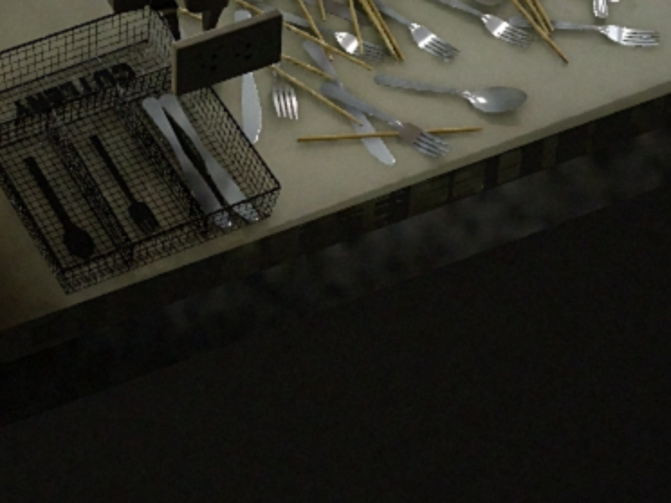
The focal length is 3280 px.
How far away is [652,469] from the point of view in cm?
427.2

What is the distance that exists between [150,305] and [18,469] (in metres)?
0.259

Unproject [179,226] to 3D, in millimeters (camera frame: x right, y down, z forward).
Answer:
(-164, -27, 3454)

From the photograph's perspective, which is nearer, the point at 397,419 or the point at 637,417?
the point at 397,419

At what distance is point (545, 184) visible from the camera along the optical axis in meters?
3.813

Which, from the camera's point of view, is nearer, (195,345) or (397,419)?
(195,345)

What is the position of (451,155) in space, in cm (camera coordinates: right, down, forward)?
(12.8, -10.5, 360.7)

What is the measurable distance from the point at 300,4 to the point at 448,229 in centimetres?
30.9

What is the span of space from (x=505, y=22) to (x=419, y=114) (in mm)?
181

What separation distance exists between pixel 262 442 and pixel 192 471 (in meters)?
0.091

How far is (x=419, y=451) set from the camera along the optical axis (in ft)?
13.036

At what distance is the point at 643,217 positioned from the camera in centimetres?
384.7

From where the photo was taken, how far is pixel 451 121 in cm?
364.1

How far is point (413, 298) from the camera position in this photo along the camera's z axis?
374.0cm

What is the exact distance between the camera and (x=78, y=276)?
346.5cm

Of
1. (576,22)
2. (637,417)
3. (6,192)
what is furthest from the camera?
(637,417)

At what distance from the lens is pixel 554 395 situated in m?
4.031
